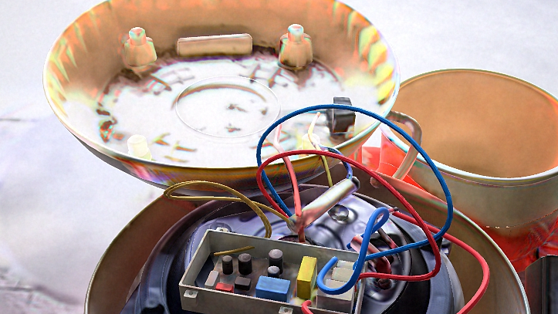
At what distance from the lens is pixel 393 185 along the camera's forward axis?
48.7cm

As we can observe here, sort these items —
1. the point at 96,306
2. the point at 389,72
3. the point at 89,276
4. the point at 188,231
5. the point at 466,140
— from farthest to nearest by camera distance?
the point at 89,276, the point at 466,140, the point at 389,72, the point at 188,231, the point at 96,306

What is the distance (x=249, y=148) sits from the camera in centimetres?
50.5

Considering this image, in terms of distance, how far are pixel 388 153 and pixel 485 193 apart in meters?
0.100

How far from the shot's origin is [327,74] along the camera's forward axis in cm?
57.5

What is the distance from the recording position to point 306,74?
1.899ft

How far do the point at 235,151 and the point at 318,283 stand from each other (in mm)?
194

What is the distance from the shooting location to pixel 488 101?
69.7 cm

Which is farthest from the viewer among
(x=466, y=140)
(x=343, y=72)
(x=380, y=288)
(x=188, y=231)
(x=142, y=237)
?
(x=466, y=140)

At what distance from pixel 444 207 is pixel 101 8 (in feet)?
1.087

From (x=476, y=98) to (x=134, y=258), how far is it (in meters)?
0.422

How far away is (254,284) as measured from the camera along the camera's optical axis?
1.177 ft

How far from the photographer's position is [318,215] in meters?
0.392

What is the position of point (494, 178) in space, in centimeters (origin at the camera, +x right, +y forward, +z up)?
(18.2, 54.4, -1.8)

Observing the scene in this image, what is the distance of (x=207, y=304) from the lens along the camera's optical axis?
1.133ft

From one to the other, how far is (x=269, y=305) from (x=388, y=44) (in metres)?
0.270

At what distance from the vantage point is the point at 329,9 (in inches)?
22.78

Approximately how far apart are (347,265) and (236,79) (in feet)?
0.844

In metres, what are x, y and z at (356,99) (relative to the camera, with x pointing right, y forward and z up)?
(0.065, 0.545, 0.049)

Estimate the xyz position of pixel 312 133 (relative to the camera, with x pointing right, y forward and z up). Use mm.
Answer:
(28, 521, 19)

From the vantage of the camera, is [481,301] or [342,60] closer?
[481,301]

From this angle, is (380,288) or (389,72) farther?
(389,72)

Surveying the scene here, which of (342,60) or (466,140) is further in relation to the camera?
(466,140)
